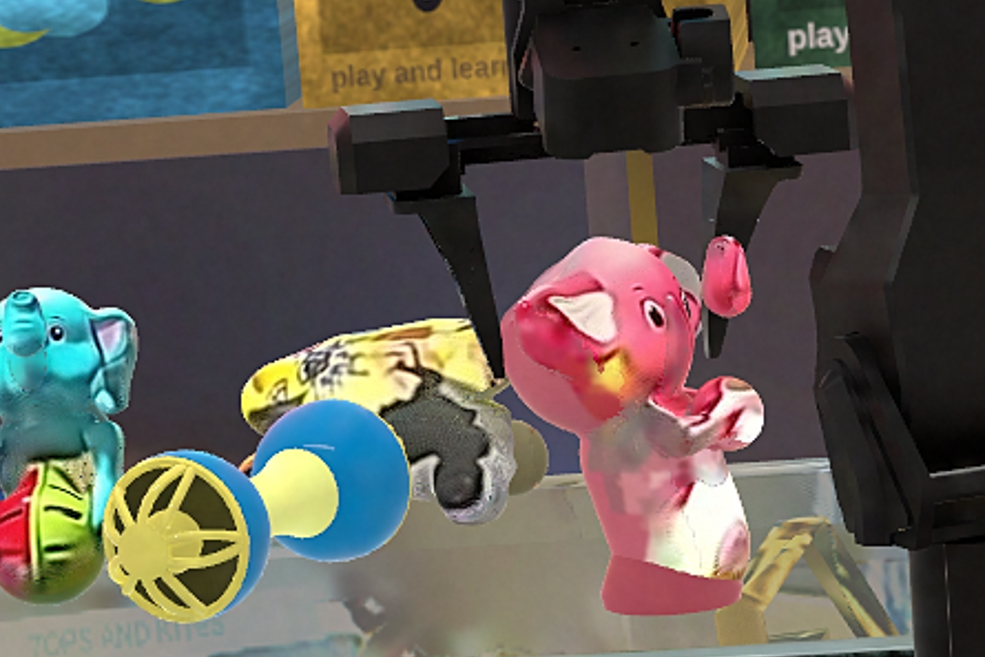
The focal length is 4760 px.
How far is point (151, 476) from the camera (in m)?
1.750
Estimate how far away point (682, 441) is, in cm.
168.3
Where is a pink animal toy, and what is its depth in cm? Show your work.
Pixel: (583, 370)
Edge pixels: (618, 239), (657, 614)
Size in the image = √((657 − 618)² + (614 − 239)²) = 377 px
Actual size ≈ 13.5 cm
Distance = focal length × actual size / size in the image = 4760 × 13.5 / 377 = 170.5 cm
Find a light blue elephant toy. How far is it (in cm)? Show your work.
Pixel: (40, 335)
Edge pixels: (17, 599), (53, 289)
Size in the image = √((53 − 17)² + (599 − 289)²) = 312 px
Actual size ≈ 11.9 cm
Distance = focal length × actual size / size in the image = 4760 × 11.9 / 312 = 181.6 cm
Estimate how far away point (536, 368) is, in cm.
169.5
